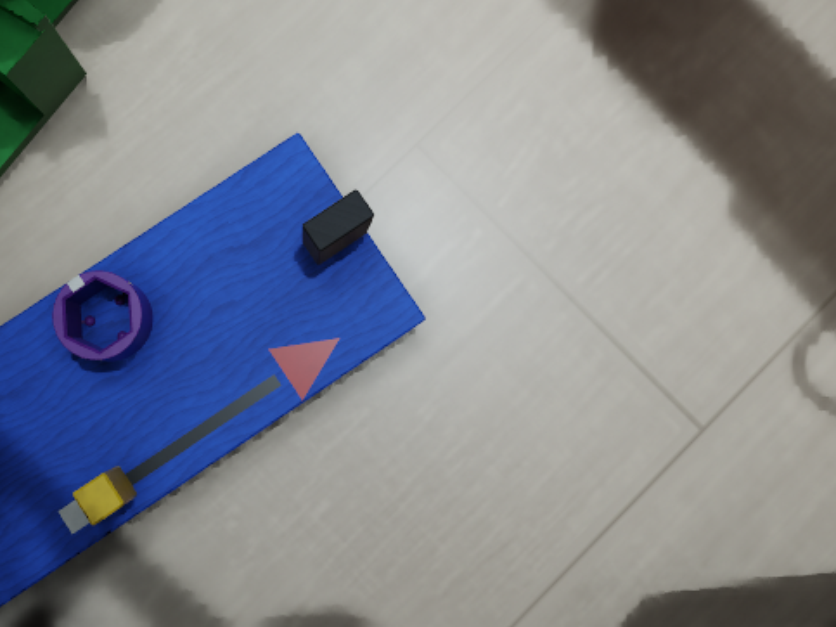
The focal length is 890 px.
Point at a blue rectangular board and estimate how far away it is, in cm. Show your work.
Location: (108, 369)
Opposite edges: (61, 285), (191, 477)
Size in the image = √((191 − 61)² + (477 − 285)²) = 232 px
True size ≈ 10.3 cm
Depth = focal length × true size ÷ size in the image = 890 × 10.3 ÷ 232 = 39.5 cm
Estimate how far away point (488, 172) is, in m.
0.442
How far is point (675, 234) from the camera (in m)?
0.439
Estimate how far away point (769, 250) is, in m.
0.439
